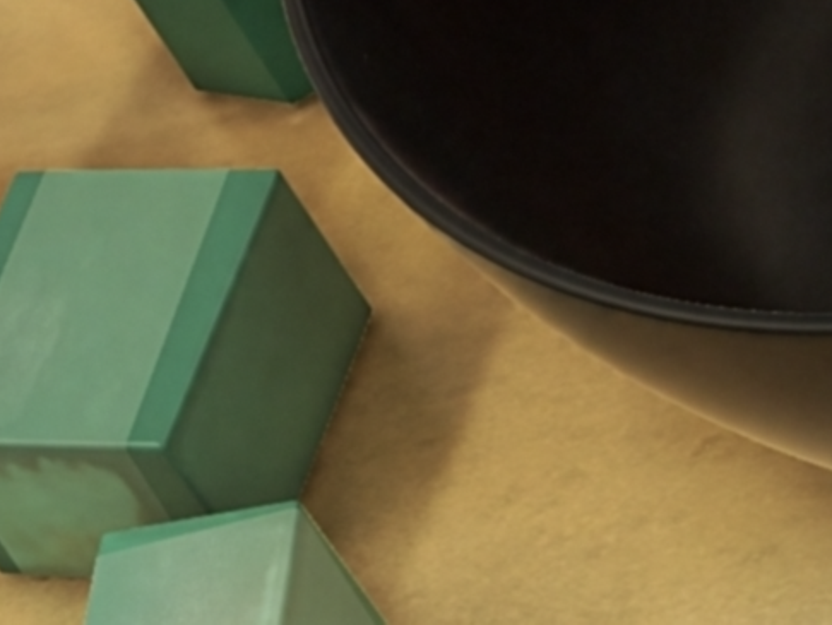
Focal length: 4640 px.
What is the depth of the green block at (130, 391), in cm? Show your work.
True size ≈ 5.2 cm
Edges: (47, 575), (233, 169)
Size in pixels = √((233 - 47)² + (575 - 169)²) = 447 px
Depth = focal length · true size / size in pixels = 4640 · 5.2 / 447 = 54.0 cm
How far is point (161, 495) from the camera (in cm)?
51.2
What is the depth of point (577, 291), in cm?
44.0
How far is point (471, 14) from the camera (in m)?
0.518
